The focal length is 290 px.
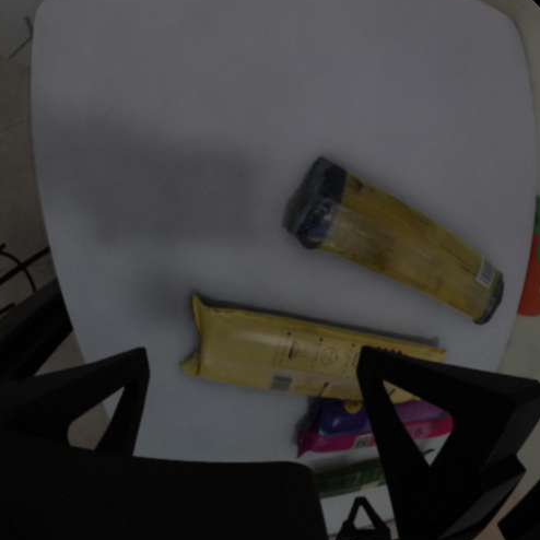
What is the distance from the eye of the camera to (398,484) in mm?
73

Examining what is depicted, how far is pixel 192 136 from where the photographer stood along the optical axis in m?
0.225

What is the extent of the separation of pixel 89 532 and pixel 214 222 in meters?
0.244

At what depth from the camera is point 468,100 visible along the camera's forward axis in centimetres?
23.9

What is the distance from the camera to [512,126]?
0.252 meters

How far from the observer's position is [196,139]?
22.6 centimetres

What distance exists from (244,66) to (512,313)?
0.472 metres

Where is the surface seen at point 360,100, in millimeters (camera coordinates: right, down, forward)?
(87, -158, 232)

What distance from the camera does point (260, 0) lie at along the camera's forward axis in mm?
190

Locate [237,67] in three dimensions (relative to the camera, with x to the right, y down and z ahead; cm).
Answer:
(-2.2, -17.8, 21.1)

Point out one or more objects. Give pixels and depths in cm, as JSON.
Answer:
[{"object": "yellow pasta bag", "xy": [324, 373], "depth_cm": 27.9}]

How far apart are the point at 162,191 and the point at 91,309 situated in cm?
14.3

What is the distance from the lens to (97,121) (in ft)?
0.677

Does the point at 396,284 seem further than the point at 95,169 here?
Yes

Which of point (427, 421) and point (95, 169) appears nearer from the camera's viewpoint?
point (95, 169)

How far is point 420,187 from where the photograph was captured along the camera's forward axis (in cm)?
26.3

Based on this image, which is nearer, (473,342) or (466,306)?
(466,306)

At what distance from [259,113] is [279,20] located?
3.97 inches
